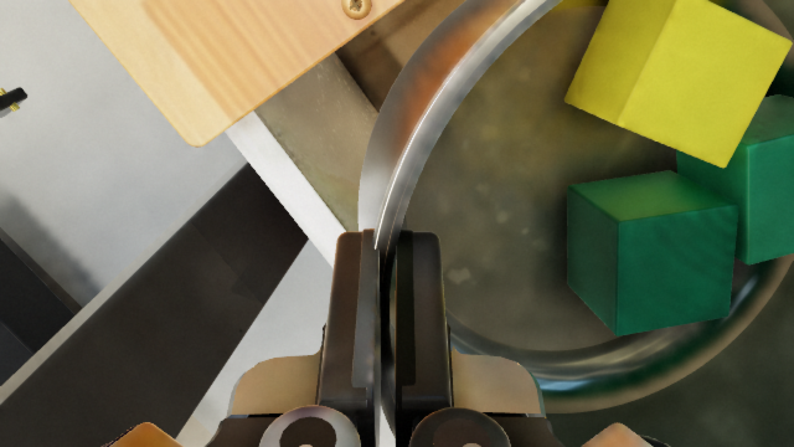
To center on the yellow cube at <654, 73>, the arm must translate right.
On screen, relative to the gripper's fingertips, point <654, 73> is higher.
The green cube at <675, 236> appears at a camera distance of 0.153m.
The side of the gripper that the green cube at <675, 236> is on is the right.
